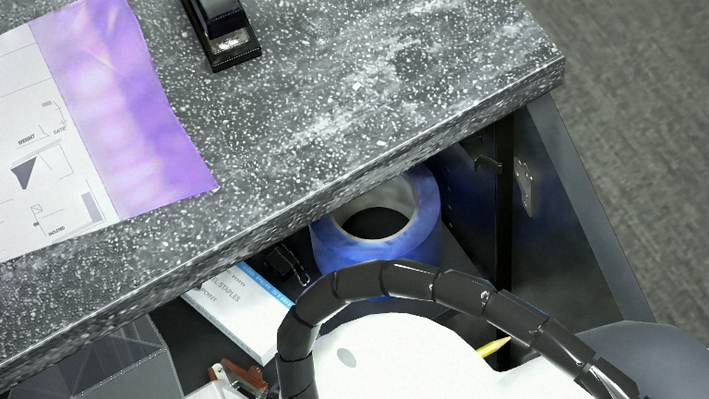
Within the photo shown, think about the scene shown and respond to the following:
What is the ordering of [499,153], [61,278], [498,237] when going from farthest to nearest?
[498,237], [499,153], [61,278]

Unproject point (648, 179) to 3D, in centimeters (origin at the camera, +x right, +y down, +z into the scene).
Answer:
(32.9, -2.2, 237.1)

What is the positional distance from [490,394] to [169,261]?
1.883 feet

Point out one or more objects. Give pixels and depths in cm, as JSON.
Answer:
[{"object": "black stapler", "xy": [218, 25], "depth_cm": 140.7}, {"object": "yellow pencil", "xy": [497, 344], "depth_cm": 152.1}, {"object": "binder clip", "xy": [287, 261], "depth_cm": 178.7}]

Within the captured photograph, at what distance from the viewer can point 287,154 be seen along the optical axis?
141.5cm

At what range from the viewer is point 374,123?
4.668 feet

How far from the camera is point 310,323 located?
0.803 meters

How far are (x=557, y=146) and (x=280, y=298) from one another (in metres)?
0.392

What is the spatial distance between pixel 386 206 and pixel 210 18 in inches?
17.87

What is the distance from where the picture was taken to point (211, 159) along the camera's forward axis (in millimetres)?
1417

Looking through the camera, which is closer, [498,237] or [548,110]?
[548,110]

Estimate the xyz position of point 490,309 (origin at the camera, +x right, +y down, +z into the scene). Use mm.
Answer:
(49, 40, 763)

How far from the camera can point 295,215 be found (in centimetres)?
141.0

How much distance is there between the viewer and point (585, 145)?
2.397m

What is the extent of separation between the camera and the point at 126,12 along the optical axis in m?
1.475

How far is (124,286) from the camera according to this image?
137.5 cm

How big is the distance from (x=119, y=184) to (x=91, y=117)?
56mm

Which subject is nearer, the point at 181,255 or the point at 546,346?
the point at 546,346
